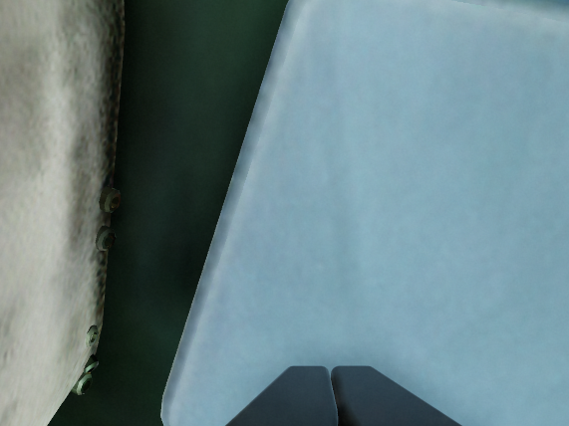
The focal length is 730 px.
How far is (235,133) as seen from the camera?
11.3cm

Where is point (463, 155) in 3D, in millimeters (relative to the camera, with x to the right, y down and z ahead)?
(18, -6, 72)

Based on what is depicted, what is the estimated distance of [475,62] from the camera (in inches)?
2.72

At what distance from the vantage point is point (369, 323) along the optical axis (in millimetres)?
82

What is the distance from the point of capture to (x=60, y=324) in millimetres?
114

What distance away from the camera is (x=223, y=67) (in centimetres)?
11.1

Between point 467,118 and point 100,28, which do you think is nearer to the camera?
point 467,118

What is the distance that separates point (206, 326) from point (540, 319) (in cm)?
4.1

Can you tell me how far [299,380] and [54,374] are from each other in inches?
2.44

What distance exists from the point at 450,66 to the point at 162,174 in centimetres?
6.3

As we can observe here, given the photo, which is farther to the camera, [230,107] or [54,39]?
[230,107]

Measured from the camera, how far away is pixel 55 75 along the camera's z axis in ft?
0.310

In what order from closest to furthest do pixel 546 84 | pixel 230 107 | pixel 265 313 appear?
pixel 546 84 < pixel 265 313 < pixel 230 107

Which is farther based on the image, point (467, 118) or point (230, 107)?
point (230, 107)

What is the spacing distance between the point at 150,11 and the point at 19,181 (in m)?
0.037

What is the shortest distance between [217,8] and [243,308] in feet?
0.152

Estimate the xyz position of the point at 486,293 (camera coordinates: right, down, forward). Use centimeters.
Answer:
(2.1, 0.8, 7.5)

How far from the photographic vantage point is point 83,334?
0.409 feet

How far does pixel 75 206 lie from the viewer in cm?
11.0

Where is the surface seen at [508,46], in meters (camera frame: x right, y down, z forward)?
(0.021, -0.015, 0.067)

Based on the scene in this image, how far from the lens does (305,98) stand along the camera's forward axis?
3.08 inches

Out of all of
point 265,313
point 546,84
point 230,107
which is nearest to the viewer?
point 546,84

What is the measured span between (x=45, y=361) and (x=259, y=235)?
0.152 ft
